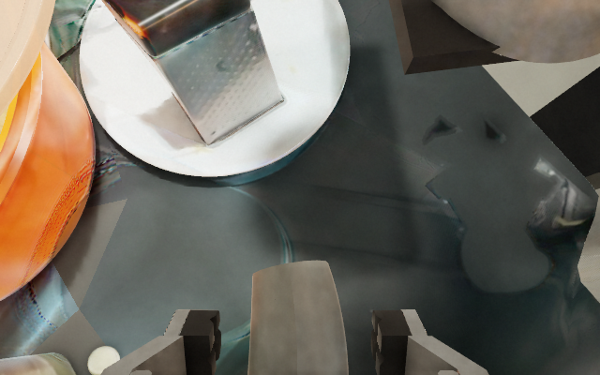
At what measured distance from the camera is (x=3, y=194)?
0.822 ft

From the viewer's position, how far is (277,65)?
0.436 m

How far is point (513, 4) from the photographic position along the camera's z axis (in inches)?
8.32

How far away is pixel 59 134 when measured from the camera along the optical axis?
0.318m

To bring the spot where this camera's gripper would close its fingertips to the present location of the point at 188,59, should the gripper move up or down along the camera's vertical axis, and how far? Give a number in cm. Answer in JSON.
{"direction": "up", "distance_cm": 14.1}

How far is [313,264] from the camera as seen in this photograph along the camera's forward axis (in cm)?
14.5

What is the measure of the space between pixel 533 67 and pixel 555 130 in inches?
23.98

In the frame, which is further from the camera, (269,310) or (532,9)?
(532,9)

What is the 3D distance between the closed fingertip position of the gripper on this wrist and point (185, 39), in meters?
0.214

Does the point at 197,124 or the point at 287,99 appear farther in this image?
the point at 287,99

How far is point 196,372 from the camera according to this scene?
5.43 inches

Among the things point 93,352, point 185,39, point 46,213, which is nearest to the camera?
point 185,39

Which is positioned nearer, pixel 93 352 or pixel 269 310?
pixel 269 310

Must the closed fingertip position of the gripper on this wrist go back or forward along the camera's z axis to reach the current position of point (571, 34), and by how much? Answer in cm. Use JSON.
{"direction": "forward", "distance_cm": 6.3}

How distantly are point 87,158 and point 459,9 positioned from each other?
0.320 m

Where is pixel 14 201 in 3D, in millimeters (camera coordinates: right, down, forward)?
(-185, 9, 278)

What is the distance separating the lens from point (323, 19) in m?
0.433

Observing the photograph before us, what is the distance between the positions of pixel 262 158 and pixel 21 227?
193 millimetres

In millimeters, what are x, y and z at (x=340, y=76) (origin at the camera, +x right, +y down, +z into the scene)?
(39, -107, 411)

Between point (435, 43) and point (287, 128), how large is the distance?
0.197 meters

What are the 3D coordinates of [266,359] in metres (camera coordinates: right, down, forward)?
(-0.010, 0.054, 0.134)

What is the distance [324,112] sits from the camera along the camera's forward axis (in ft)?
1.321

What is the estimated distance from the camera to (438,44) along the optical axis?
0.233m

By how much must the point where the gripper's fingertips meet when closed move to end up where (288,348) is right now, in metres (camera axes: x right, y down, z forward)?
(-0.002, 0.000, -0.022)

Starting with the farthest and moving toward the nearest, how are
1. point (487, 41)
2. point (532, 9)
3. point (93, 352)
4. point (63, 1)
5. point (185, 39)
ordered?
point (63, 1), point (93, 352), point (185, 39), point (487, 41), point (532, 9)

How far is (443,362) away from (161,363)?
82 mm

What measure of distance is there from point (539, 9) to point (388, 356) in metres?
0.181
